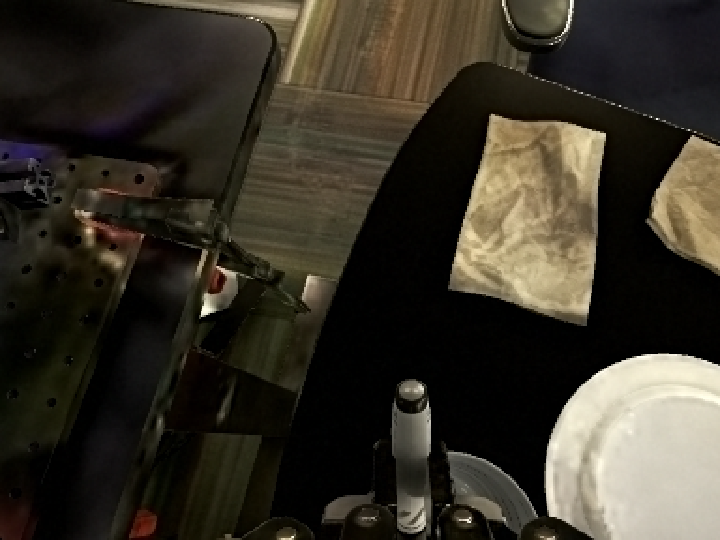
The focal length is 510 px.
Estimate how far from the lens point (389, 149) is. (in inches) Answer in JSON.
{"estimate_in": 49.2}
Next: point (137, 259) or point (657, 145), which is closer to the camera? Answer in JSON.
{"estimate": "point (137, 259)"}
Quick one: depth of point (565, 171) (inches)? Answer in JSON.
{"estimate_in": 16.0}
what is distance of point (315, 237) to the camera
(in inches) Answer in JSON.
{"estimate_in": 47.0}
